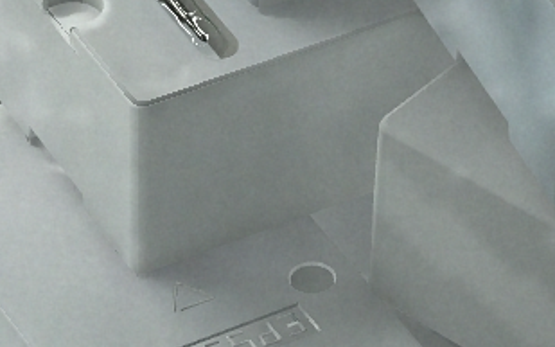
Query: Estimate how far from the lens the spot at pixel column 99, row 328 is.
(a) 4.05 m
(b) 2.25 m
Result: b
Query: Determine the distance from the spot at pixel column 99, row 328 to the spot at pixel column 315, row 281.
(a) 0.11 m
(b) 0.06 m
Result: a
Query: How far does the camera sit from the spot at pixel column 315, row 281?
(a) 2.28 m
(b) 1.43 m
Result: a
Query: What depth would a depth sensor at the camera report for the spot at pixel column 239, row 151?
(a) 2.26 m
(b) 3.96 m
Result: a
